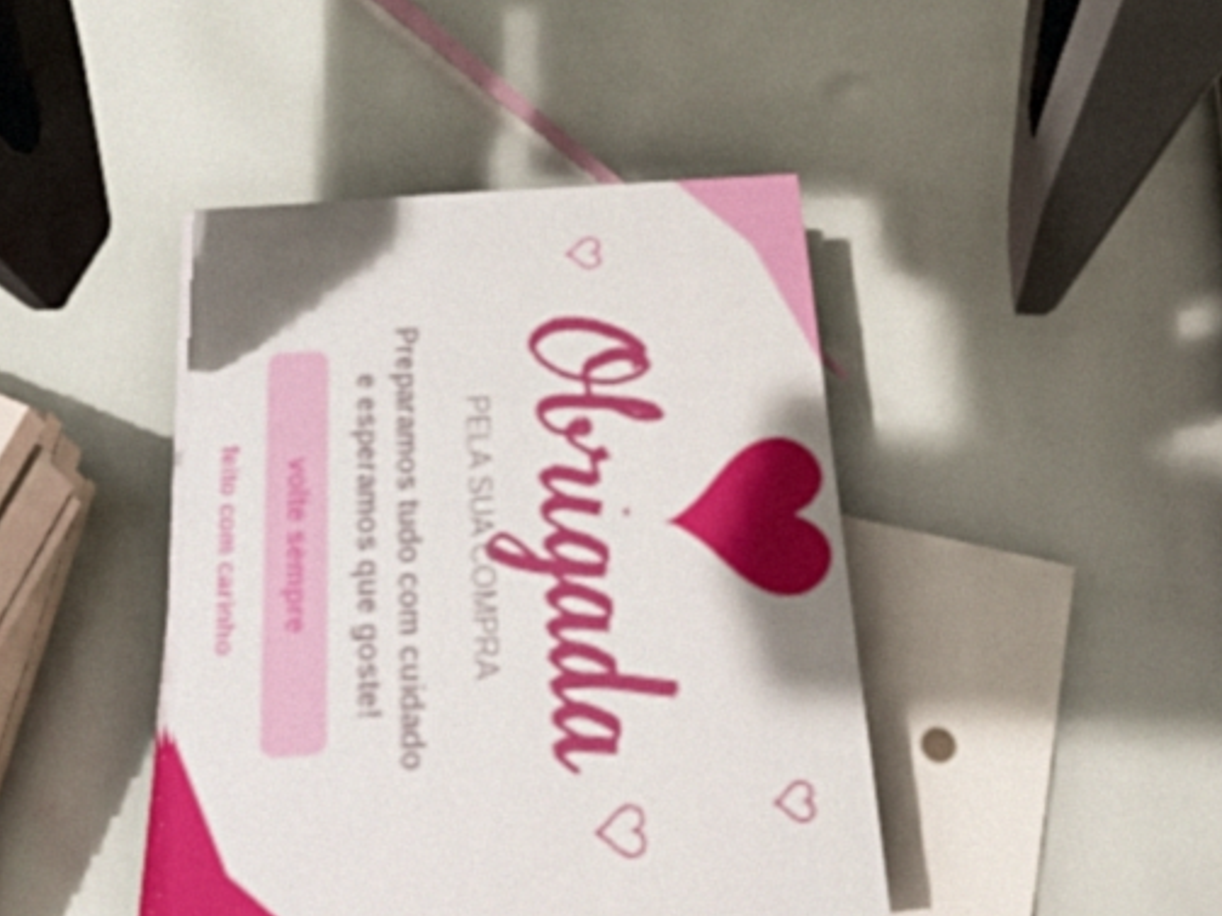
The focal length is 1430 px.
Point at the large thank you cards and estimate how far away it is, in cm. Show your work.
Position in the image: (528, 739)
Edge pixels: (170, 561), (847, 577)
Span in pixels = sqrt((847 - 170)^2 + (577 - 561)^2) = 677 px
Physical span: about 7.1 cm
Distance = focal length * physical span / span in pixels = 1430 * 7.1 / 677 = 15.0 cm
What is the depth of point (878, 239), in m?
0.186
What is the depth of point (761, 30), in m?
0.197
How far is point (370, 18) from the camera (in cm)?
19.9
